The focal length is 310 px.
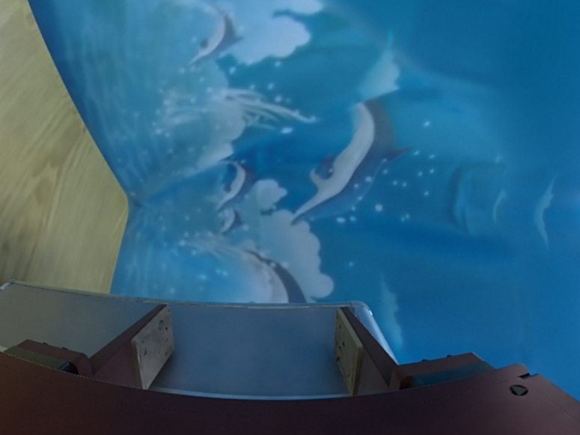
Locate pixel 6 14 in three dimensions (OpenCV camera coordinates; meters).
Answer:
(-0.237, -0.172, 0.140)

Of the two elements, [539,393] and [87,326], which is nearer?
[539,393]

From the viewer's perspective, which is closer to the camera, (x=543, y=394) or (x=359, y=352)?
(x=543, y=394)

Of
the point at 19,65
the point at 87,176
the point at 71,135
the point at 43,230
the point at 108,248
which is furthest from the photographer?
the point at 108,248

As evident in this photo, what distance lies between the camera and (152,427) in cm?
4.1

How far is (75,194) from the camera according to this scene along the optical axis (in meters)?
0.30

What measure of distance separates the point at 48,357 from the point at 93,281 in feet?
1.11

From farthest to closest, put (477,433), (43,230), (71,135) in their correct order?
1. (71,135)
2. (43,230)
3. (477,433)

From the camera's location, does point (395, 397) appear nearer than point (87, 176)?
Yes

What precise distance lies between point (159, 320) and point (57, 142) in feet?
0.87

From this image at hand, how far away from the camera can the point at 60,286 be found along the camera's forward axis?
265mm

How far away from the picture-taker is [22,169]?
20.6 centimetres

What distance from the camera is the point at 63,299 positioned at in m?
0.16

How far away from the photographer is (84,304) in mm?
163

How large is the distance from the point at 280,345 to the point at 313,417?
100 millimetres

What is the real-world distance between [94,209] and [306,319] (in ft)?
1.05

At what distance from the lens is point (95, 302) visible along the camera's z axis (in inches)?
6.59

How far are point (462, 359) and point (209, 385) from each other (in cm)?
9.6

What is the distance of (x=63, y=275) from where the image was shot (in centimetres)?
27.4

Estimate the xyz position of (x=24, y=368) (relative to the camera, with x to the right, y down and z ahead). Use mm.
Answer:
(-61, 35, 47)

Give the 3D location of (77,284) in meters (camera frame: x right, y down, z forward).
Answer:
(-0.250, 0.080, 0.300)

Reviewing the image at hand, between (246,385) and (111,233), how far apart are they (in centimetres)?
36.5

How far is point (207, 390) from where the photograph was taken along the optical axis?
0.358ft
